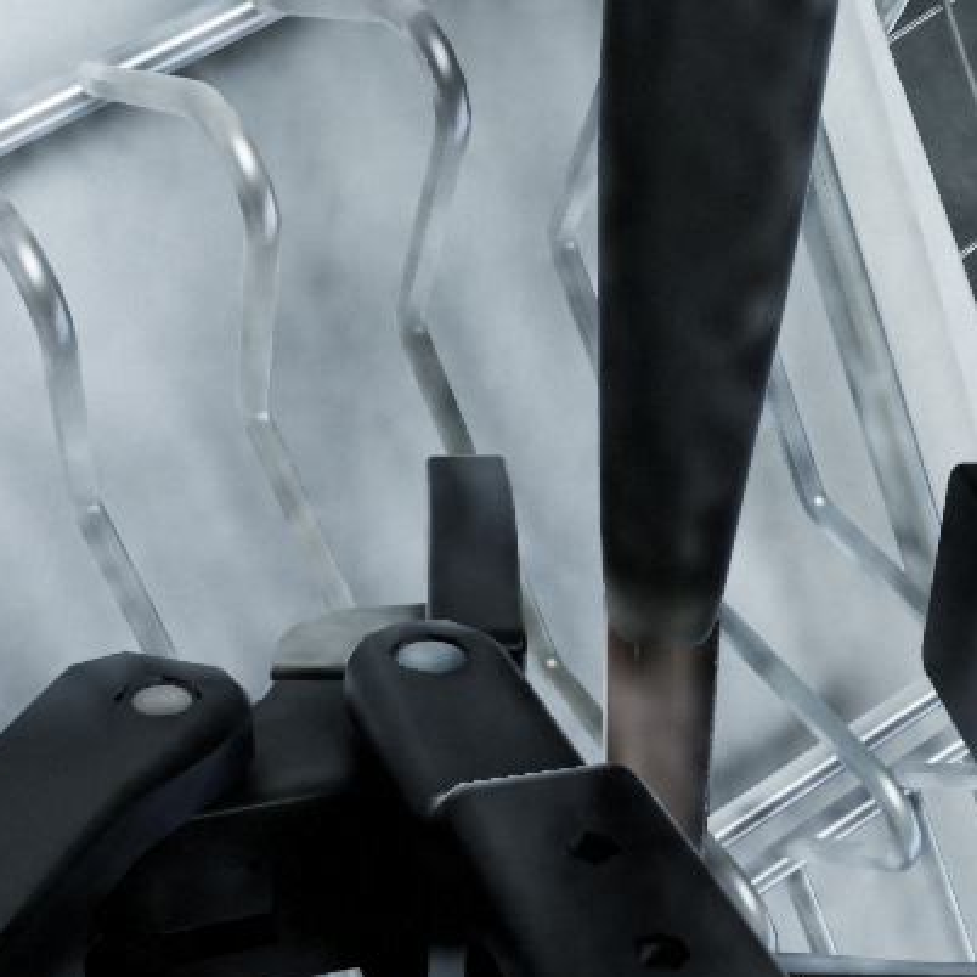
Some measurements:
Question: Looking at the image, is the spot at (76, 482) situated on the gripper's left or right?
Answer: left

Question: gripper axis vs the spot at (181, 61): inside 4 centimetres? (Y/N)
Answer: N

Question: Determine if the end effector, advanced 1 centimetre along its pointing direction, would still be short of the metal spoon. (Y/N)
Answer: Y

